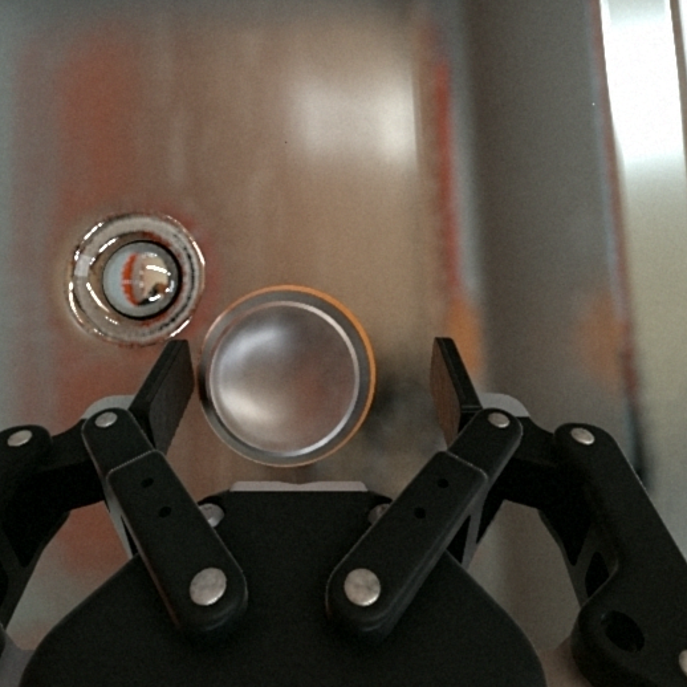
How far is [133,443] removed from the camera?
4.41 inches

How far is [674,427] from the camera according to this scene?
13.0 cm

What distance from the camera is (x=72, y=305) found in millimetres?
233

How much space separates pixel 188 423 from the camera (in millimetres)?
238

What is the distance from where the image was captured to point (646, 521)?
0.316ft

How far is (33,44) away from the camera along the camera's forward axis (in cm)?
22.4

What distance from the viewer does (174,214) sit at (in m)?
0.235

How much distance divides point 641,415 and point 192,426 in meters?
0.192

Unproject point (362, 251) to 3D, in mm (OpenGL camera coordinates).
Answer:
(10, 50, -238)

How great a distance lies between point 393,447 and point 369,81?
0.639 ft

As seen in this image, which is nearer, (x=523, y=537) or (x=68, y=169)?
(x=523, y=537)

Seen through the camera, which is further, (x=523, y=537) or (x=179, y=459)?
(x=179, y=459)

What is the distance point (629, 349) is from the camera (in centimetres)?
12.9

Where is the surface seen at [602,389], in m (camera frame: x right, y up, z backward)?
(0.077, -0.012, -0.141)

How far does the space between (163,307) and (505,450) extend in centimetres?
19.5

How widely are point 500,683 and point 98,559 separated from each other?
22.3cm

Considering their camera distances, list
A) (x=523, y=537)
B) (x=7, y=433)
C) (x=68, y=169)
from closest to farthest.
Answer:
(x=7, y=433)
(x=523, y=537)
(x=68, y=169)
